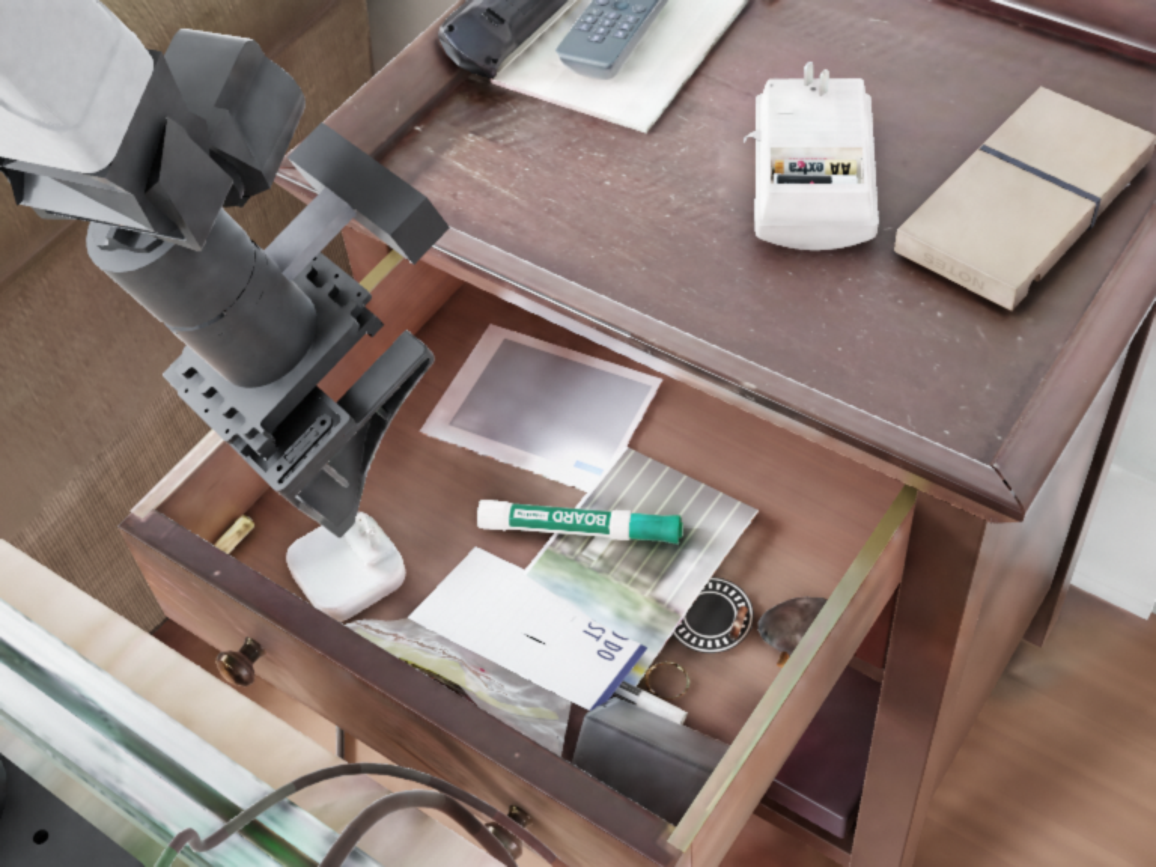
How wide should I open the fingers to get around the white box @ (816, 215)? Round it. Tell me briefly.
I'd say 7 cm.
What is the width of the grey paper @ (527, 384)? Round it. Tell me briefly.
My estimate is 13 cm.
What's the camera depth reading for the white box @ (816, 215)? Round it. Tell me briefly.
90 cm, roughly.
